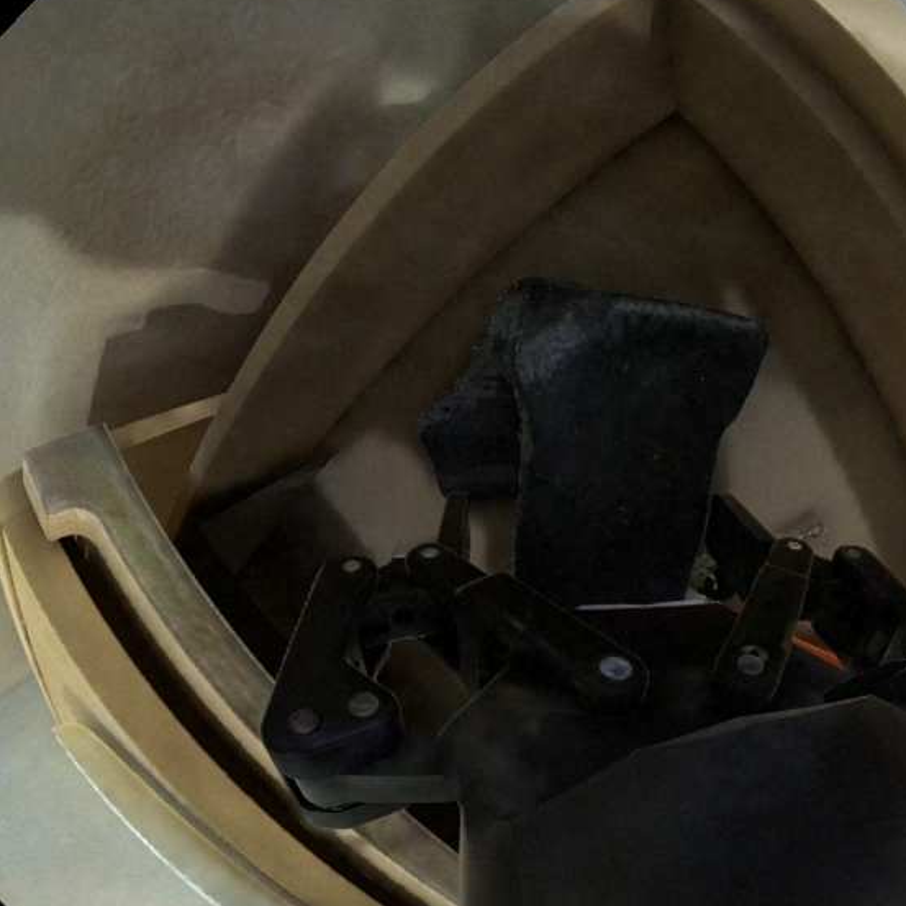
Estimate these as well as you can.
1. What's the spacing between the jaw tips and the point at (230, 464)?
roughly 0.145 metres
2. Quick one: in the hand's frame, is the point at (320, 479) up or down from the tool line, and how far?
down: 0.025 metres
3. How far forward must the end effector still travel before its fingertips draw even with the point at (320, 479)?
roughly 0.089 metres
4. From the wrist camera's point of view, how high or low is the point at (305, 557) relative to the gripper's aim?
down: 0.084 metres
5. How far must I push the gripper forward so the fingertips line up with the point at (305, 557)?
roughly 0.098 metres
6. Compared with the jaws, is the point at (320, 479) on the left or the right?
left
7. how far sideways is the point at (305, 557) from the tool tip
left: 0.164 metres
